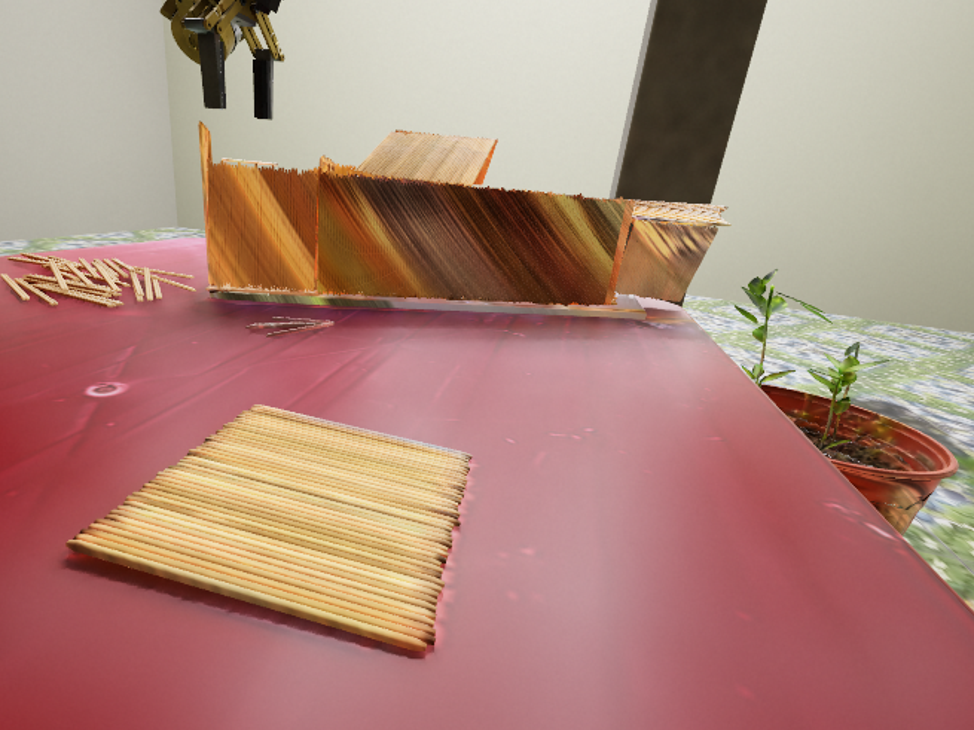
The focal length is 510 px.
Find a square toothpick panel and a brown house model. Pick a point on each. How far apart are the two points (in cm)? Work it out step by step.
Square toothpick panel: at (296, 530), depth ≈ 10.1 cm
Brown house model: at (293, 228), depth ≈ 26.5 cm
Gap across the image ≈ 11.3 cm
Depth gap = 26.5 − 10.1 = 16.4 cm
Distance = √(gap across the image² + depth gap²) = √(11.3² + 16.4²) = 19.9 cm
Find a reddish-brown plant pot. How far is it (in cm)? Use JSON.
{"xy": [887, 446], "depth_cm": 85.9}
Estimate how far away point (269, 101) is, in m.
0.672
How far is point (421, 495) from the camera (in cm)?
11.7
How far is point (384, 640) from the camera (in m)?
0.080
